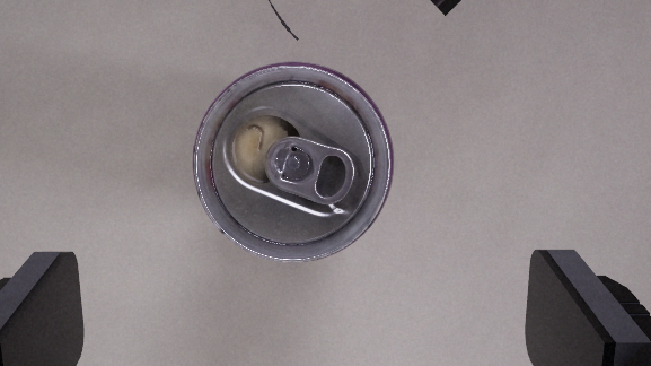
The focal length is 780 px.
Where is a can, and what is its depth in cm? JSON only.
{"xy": [284, 201], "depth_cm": 21.4}
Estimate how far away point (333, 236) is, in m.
0.21
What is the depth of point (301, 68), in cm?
20.8
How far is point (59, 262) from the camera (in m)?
0.14
